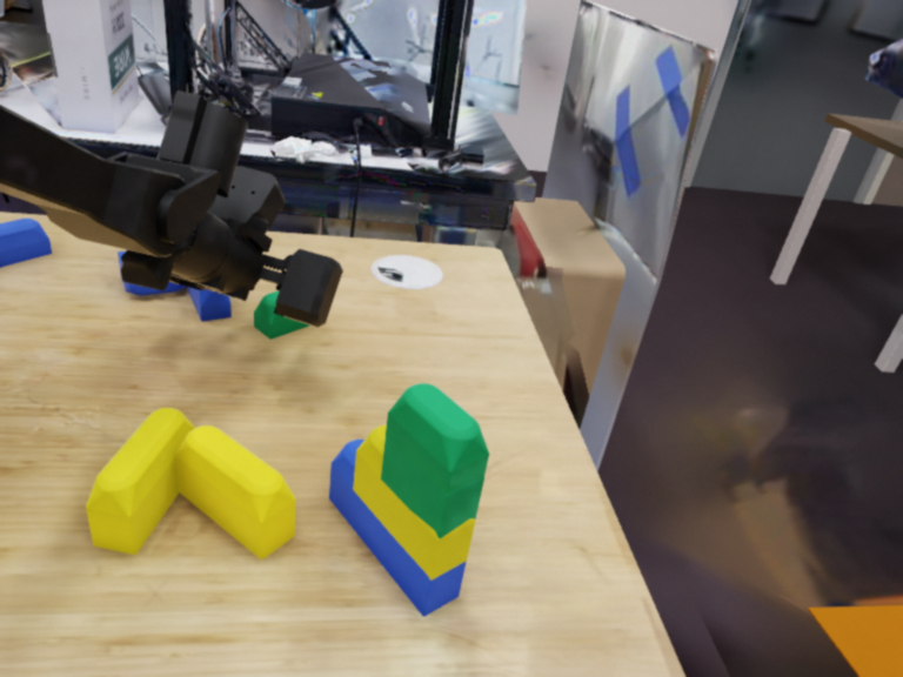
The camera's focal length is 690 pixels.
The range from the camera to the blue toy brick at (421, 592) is 0.464 meters.
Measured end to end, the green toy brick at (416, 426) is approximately 0.070 meters.
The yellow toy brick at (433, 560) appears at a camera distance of 0.442 meters.
